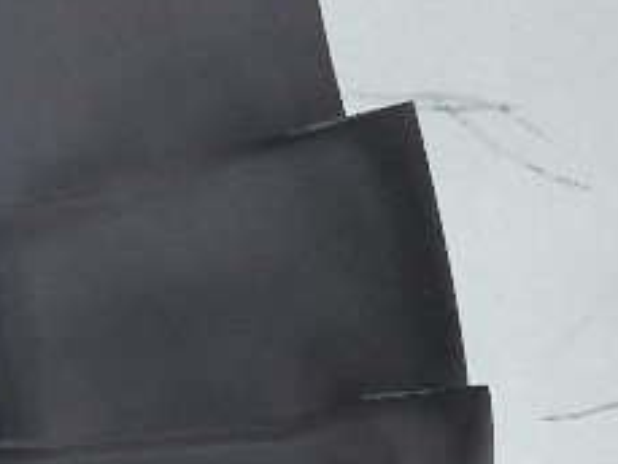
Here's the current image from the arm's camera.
<question>Work out how far the spot at pixel (x=255, y=254) is from the camera's viewpoint.
A) 3.6 centimetres
B) 2.2 centimetres
C) 10.3 centimetres
D) 6.1 centimetres</question>
<answer>C</answer>
<question>Can you tell how far the spot at pixel (x=419, y=419) is from the camera?
A) 10.0 centimetres
B) 6.9 centimetres
C) 4.8 centimetres</question>
<answer>A</answer>
<question>Checking: how far is the spot at pixel (x=206, y=182) from my camera right now?
A) 6.8 centimetres
B) 10.3 centimetres</question>
<answer>B</answer>
